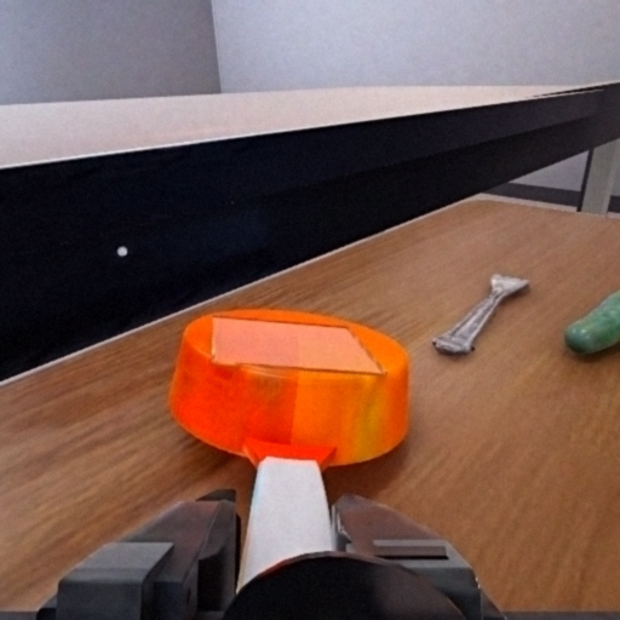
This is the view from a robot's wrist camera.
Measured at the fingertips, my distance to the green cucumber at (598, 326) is 19.3 centimeters.
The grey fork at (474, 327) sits 26.2 centimeters from the camera.
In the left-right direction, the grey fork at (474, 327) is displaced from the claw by 9.2 centimeters to the right.
